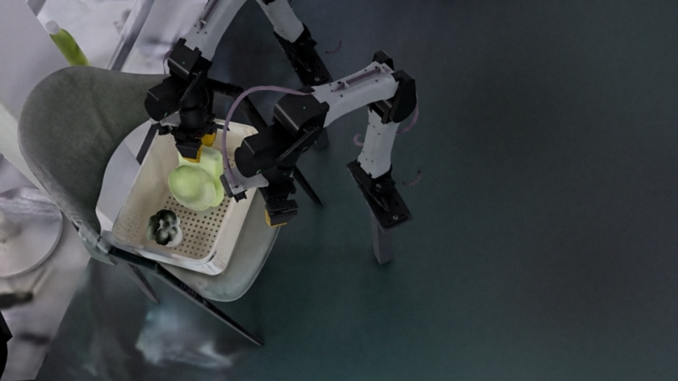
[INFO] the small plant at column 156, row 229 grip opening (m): 0.08
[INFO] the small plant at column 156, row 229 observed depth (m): 1.60
